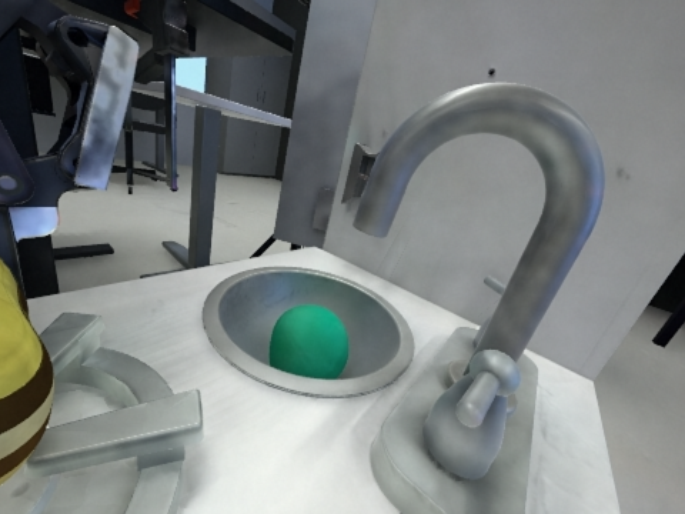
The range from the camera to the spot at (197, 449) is eleven centimetres.
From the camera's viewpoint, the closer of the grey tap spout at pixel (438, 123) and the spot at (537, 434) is the grey tap spout at pixel (438, 123).
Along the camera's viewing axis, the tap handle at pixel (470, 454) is eleven centimetres out.
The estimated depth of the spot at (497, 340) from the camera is fifteen centimetres.
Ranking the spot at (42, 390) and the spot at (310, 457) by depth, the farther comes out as the spot at (310, 457).
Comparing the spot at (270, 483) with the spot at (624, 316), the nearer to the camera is the spot at (270, 483).
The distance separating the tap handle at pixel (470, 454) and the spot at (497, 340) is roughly six centimetres.
